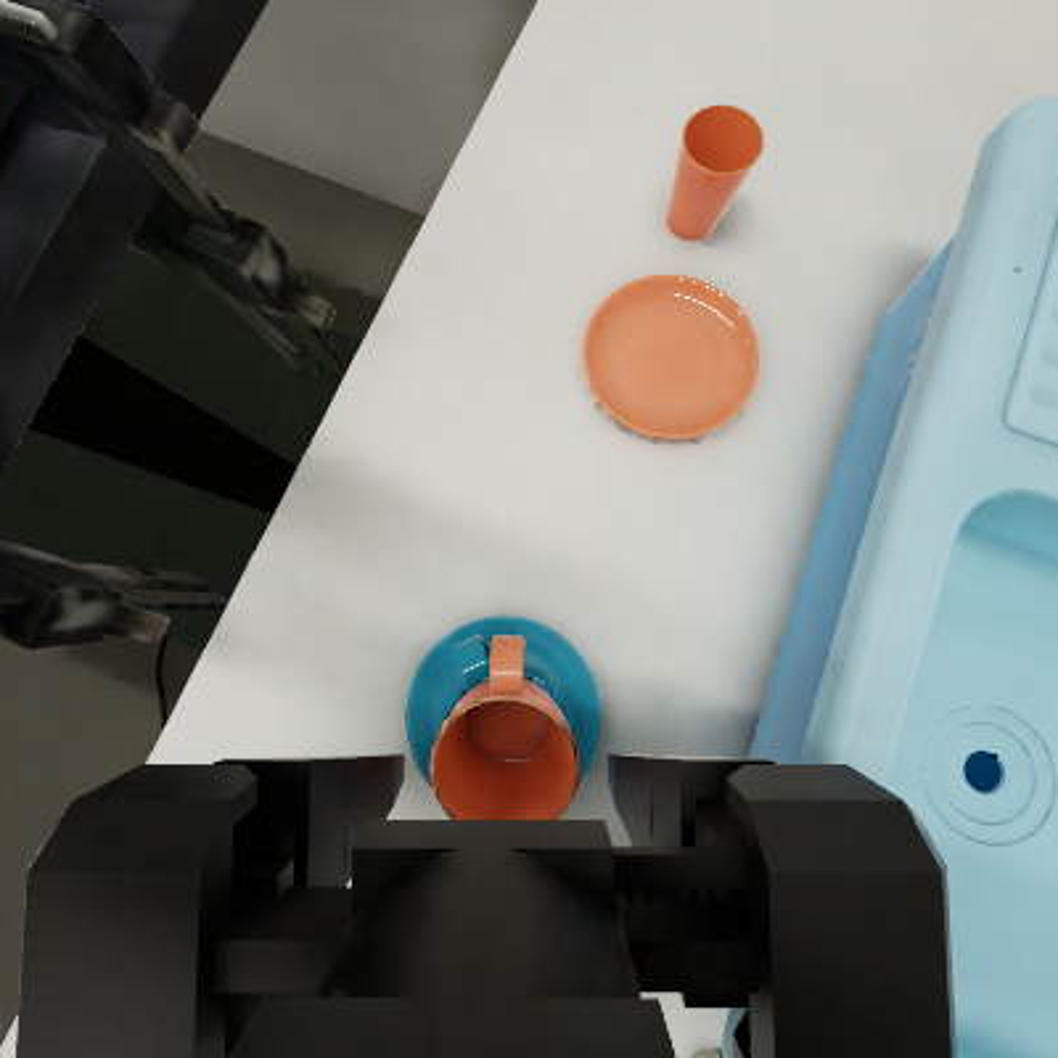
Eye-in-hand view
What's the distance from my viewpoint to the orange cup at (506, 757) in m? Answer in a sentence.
I'd estimate 0.23 m.
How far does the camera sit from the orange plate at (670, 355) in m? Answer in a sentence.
I'd estimate 0.28 m.
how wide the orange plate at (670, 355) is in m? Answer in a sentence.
It's about 0.10 m across.
